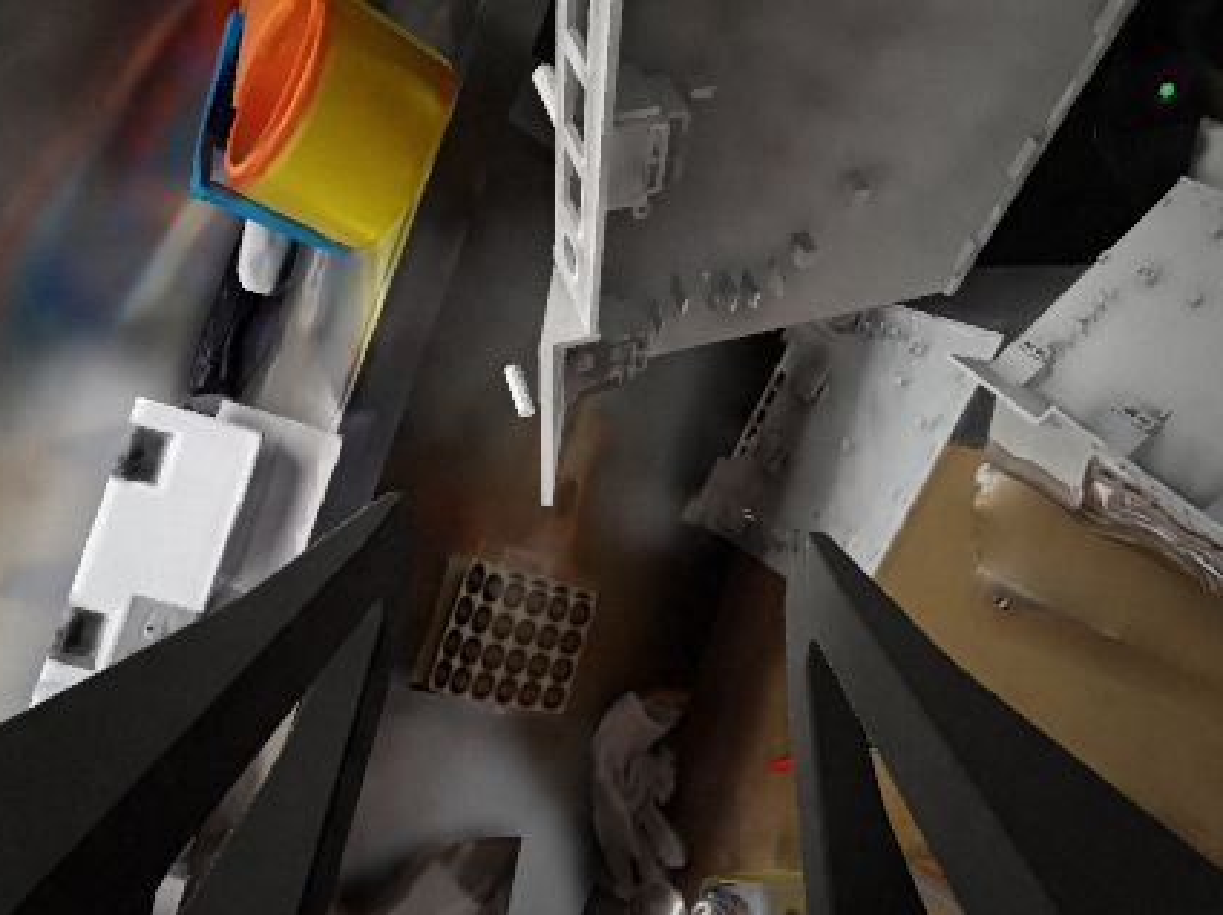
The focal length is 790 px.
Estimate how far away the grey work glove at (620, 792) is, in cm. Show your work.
Actual size ≈ 6.1 cm
Edge pixels: (593, 793), (670, 791)
Size in pixels = sqrt((670 - 593)^2 + (793 - 791)^2) = 77 px
Distance from the camera = focal length * actual size / size in pixels = 790 * 6.1 / 77 = 62.6 cm
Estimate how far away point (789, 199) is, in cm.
19.7
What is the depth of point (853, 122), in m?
0.182
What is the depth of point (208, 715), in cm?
6.1
